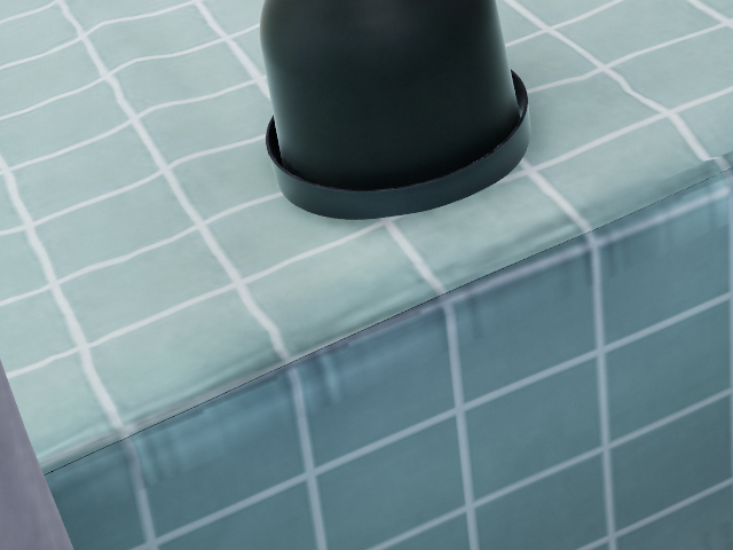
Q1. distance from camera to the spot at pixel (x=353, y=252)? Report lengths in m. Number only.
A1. 0.456

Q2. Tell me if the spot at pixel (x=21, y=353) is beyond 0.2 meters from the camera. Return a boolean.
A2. true

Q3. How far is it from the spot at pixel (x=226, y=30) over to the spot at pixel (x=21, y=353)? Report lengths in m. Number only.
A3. 0.190

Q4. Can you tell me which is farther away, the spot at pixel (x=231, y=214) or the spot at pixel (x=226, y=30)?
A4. spot at pixel (x=226, y=30)

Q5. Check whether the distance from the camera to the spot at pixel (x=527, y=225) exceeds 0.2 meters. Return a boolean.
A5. true

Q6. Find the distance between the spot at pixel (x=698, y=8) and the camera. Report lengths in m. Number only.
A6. 0.538

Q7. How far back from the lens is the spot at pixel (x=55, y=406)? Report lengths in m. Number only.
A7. 0.427

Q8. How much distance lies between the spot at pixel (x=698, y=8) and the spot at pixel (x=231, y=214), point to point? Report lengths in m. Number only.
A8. 0.178

